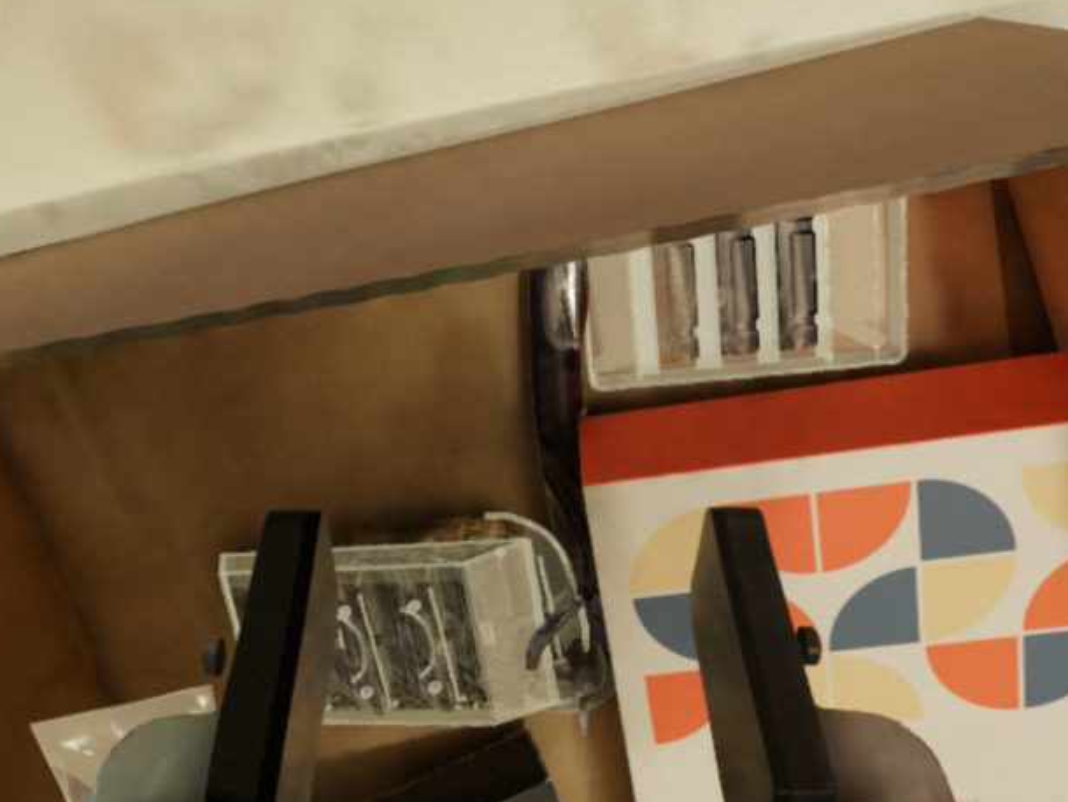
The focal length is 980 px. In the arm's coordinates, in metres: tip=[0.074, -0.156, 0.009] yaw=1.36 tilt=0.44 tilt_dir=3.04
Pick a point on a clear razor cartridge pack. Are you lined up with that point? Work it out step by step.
Clear razor cartridge pack: at (458, 597)
Going straight down, the gripper lands at: (523, 329)
Gap right in the picture ~ -0.015 m
Gap up in the picture ~ -0.064 m
Picture right, in the arm's axes = (cos(yaw), sin(yaw)) = (cos(1.36), sin(1.36)) = (0.209, 0.978)
Picture up, in the arm's axes = (-sin(yaw), cos(yaw)) = (-0.978, 0.209)
Move = gap right * picture right + gap up * picture up = -0.015 * (0.209, 0.978) + (-0.064) * (-0.978, 0.209) = (0.059, -0.028) m
Target = tip + move = (0.074, -0.156) + (0.059, -0.028) = (0.133, -0.184) m
Length of the move = sqrt(0.059**2 + (-0.028)**2) = 0.065 m
Lined up (within 0.02 m)? 0.065 >= 0.02, so no
